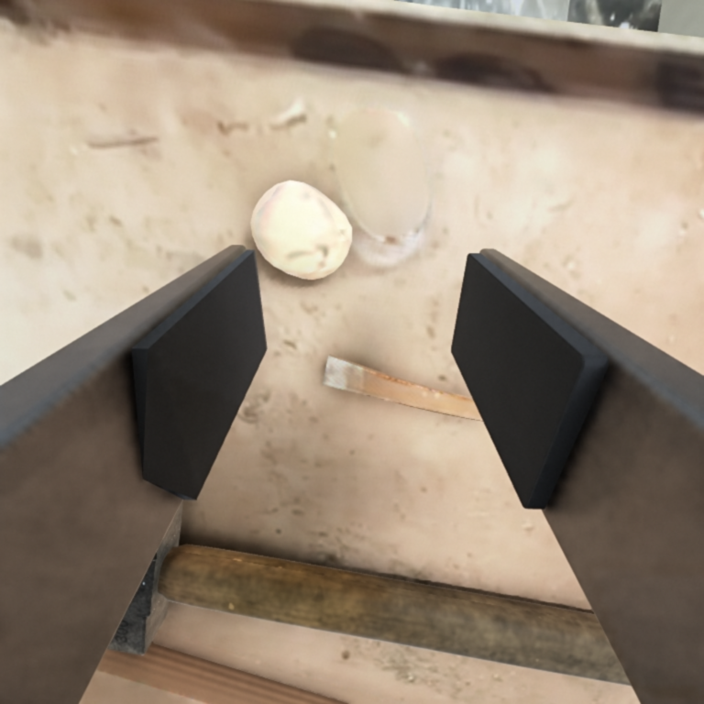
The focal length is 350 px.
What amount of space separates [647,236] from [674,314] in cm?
3.5

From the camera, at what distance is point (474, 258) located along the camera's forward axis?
0.08m

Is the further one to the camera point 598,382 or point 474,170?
point 474,170

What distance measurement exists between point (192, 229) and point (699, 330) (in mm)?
217

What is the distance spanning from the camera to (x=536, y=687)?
181mm

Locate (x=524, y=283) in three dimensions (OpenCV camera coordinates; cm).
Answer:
(3.1, -1.2, 6.3)

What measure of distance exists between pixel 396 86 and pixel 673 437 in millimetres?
149

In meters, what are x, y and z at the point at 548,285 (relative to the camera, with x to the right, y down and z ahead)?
(0.035, -0.012, 0.061)

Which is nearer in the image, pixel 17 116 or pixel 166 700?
pixel 17 116

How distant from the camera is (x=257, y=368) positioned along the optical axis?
8.9 centimetres

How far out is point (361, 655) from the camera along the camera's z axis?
0.591 feet

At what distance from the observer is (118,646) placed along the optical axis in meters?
0.15

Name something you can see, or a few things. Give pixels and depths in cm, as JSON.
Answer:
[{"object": "wooden handled hammer", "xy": [325, 599], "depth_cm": 15.2}]

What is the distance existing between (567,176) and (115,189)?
0.18 metres

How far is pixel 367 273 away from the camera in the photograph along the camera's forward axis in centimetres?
14.5

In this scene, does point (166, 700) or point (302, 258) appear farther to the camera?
point (166, 700)

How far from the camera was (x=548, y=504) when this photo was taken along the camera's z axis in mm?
53

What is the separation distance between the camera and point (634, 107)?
0.13 metres
